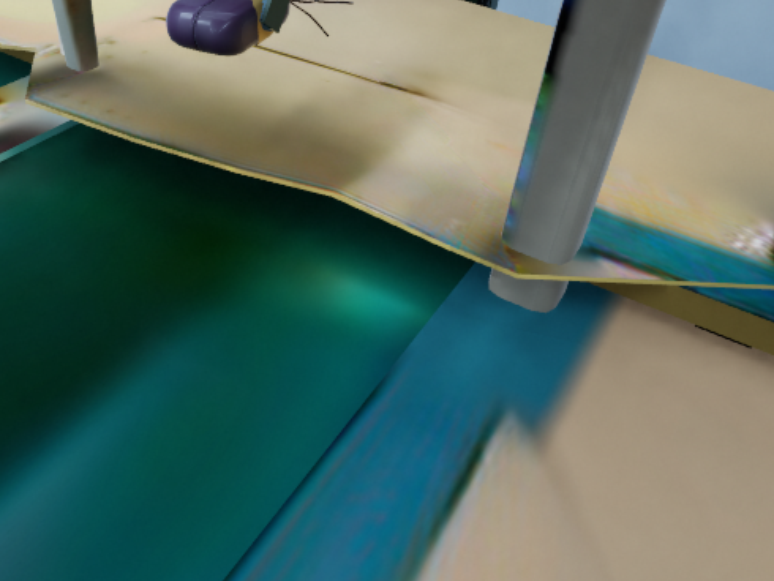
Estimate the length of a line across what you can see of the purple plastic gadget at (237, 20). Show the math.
Physical span ≈ 5.8 cm
Endpoints: (196, 44), (262, 7)
Span in the image = √((262 - 196)² + (44 - 7)²) = 76 px
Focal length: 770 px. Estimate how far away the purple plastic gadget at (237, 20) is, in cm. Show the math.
Distance from the camera = focal length × physical span / span in the image = 770 × 5.8 / 76 = 58.8 cm
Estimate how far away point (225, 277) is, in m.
0.59
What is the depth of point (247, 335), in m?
0.54
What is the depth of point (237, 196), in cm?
67.7
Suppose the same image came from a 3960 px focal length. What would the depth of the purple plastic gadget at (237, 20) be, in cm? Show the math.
Distance from the camera = focal length × physical span / span in the image = 3960 × 5.8 / 76 = 302.2 cm
